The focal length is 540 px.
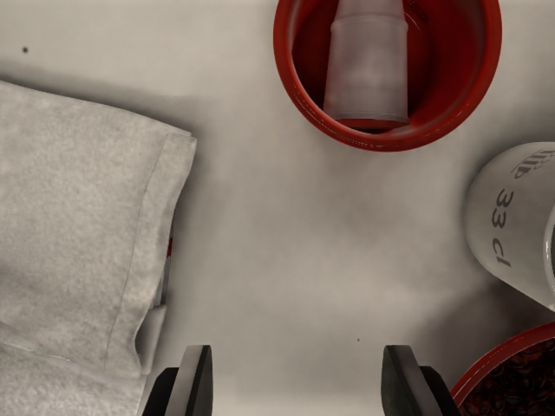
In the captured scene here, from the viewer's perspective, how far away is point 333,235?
307mm

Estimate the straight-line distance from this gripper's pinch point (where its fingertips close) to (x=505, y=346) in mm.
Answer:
135

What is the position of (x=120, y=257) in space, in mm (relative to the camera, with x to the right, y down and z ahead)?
(-84, 27, 289)

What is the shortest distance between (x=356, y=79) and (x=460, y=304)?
0.147m

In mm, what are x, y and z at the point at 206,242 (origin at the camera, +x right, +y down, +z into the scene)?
(-41, 20, 310)

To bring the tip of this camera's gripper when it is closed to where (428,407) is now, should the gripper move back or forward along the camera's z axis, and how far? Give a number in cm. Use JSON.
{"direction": "back", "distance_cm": 3.7}

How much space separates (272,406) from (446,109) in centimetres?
19.9

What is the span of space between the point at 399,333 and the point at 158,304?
140 millimetres

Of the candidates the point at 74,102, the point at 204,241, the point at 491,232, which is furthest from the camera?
the point at 204,241

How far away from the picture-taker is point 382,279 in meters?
0.310

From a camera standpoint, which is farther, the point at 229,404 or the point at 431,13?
the point at 229,404

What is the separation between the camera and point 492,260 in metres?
0.272

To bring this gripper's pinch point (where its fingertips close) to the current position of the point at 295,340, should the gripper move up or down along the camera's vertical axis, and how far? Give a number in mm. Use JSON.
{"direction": "down", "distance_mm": 30}

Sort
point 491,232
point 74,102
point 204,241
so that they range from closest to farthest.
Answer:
point 491,232, point 74,102, point 204,241

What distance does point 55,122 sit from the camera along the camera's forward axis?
0.920ft

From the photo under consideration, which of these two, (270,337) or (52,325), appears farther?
(270,337)

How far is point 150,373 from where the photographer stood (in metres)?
0.320

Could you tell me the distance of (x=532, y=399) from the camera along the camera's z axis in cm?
28.7

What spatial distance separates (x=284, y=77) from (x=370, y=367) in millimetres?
184

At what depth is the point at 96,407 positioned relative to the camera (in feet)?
1.059

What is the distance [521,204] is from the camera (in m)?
0.233

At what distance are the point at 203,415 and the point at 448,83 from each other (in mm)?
189

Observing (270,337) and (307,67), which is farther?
(270,337)

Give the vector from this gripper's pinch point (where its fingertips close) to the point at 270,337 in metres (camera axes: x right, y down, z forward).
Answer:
(-0.010, 0.028, 0.151)

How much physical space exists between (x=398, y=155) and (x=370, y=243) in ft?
0.172

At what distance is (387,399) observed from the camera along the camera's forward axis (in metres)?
0.153

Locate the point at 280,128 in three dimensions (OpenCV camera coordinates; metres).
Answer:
(0.002, -0.044, 0.301)
